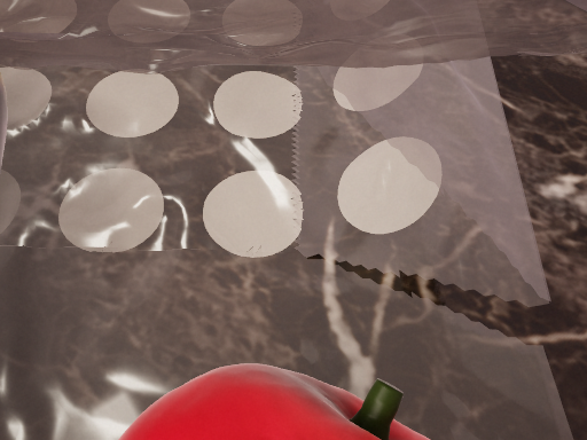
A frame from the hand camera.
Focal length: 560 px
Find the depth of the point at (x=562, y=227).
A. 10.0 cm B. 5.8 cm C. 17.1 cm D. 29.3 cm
C
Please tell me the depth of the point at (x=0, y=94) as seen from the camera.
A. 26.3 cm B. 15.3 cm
B
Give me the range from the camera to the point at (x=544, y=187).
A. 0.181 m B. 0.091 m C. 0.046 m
A
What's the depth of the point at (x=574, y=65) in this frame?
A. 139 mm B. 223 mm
B
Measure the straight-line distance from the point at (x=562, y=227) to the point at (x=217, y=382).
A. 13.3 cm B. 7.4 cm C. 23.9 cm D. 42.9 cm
A
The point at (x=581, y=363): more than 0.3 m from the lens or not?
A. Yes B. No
B
